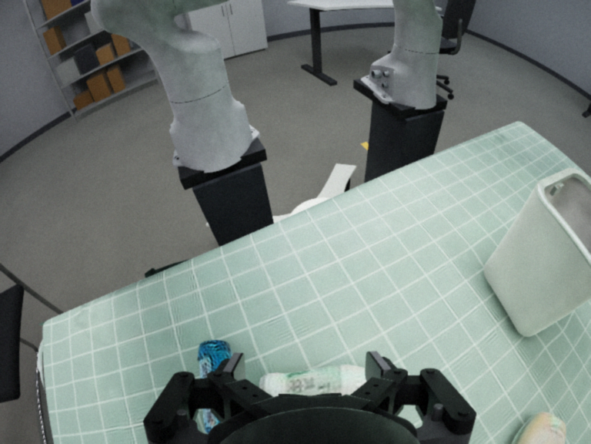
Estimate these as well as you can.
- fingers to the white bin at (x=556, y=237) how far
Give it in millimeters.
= 274
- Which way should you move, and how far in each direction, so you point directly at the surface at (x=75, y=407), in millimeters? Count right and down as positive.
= (-319, +153)
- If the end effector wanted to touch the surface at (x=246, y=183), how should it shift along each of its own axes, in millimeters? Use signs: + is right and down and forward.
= (-104, -213, +345)
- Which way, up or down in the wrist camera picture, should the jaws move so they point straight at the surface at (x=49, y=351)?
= down
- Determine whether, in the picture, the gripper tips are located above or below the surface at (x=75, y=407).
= Above
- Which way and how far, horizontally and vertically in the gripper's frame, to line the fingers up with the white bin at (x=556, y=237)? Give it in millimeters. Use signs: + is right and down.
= (+259, -86)
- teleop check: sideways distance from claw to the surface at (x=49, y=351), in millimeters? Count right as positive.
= -407
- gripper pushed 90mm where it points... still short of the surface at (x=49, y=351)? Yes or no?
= Yes
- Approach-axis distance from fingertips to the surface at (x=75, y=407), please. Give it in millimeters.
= 83
